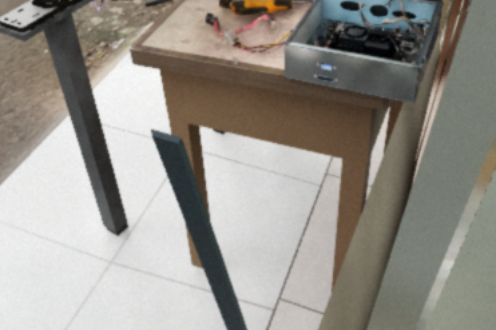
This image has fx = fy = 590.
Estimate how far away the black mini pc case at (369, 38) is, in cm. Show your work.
Physical size ≈ 19.9 cm
Endpoints: (296, 24), (431, 51)
Apparent size = √((431 - 296)² + (51 - 24)²) = 138 px
Distance = focal length × physical size / apparent size = 590 × 19.9 / 138 = 85.1 cm
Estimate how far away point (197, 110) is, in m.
1.064
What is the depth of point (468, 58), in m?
0.273
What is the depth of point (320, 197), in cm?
153.1
